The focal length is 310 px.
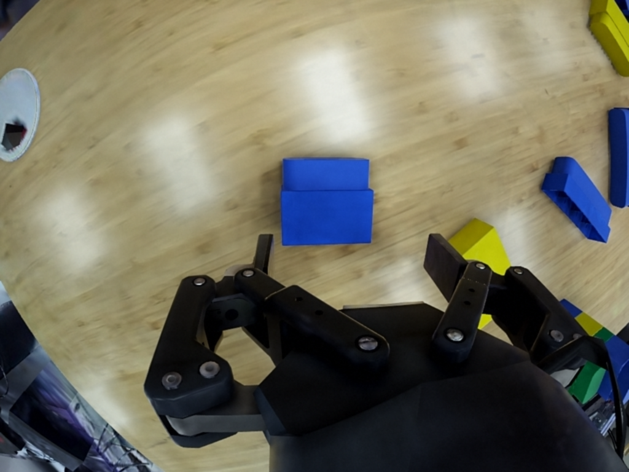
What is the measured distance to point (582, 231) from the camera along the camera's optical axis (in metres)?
0.27

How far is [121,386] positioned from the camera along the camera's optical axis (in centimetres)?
27.6

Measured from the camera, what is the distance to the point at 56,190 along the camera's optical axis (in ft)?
0.68

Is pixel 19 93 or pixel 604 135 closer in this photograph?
pixel 19 93

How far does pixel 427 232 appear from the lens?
0.820 ft

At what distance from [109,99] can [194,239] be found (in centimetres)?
13.9

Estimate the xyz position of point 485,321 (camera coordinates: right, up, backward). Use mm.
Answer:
(163, -81, -252)

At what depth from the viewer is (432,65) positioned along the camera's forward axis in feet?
0.68

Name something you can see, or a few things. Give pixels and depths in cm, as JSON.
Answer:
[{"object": "grommet cap", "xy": [19, 91], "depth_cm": 16.8}, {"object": "long blue building block", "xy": [564, 188], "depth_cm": 21.5}, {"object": "small blue building block", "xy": [313, 196], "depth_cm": 20.0}]

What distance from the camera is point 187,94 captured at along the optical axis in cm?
19.9

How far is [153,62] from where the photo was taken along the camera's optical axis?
0.614ft

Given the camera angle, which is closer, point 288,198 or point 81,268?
point 288,198

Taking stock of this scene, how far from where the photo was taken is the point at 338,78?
20.6 centimetres

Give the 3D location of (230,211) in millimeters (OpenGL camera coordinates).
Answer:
(-65, 19, -229)

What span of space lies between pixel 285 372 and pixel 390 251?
0.19 metres

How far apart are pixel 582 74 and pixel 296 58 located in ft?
1.04

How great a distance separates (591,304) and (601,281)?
1.47 inches

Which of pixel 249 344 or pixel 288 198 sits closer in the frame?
pixel 288 198
